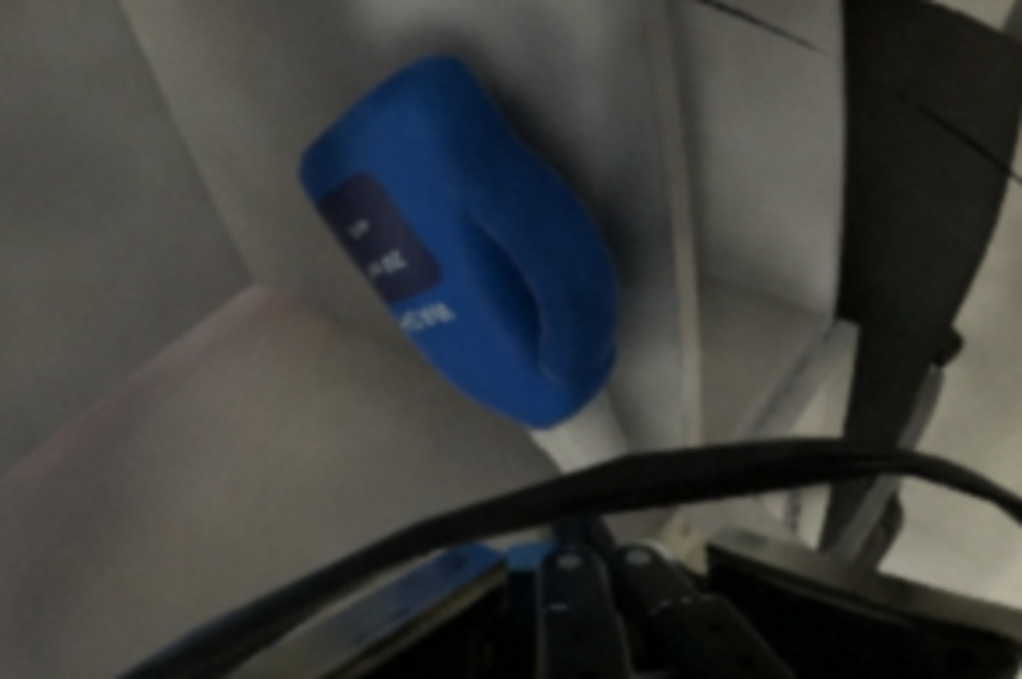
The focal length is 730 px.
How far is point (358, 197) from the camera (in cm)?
18.2
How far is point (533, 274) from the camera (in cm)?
16.5
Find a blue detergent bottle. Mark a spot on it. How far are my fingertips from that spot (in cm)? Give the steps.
Where the fingertips would meet: at (558, 516), depth ≈ 16.9 cm
Blue detergent bottle: at (386, 197), depth ≈ 17.4 cm
Forward = object depth − fingertip depth = 17.4 − 16.9 = 0.5 cm
Right of the fingertips ≈ -4.1 cm
Down from the fingertips ≈ -7.8 cm
Distance = √(forward² + right² + down²) = √(0.5² + (-4.1)² + (-7.8)²) = 8.8 cm
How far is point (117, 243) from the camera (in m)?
0.347
